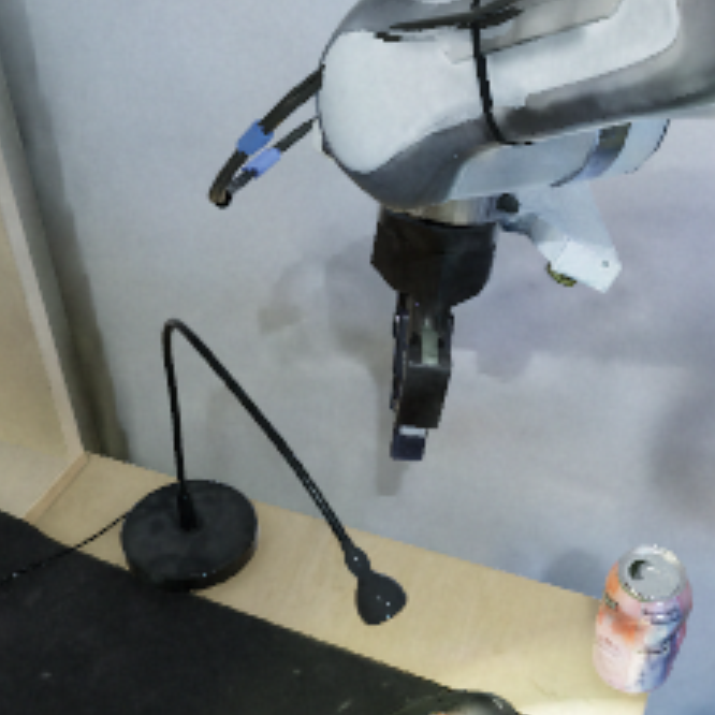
Q1. What's the distance from my viewpoint to the black reading light seen at 217,539? Give it in meters. Just the number.
A1. 1.06

Q2. Pixel 629,481 — depth? Give it in meters. Just the number.
A2. 1.40

Q3. Now find how far the black reading light seen at 217,539 is from pixel 426,571. Give it in meters. Just the number.
A3. 0.19

Q4. Camera-to-pixel 426,571 range? Give it in meters. Just the number.
A4. 1.05

Q5. How far apart, point to point, are the pink drink can seen at 623,636 and pixel 481,516? Give it in meters. Just the number.
A5. 0.63

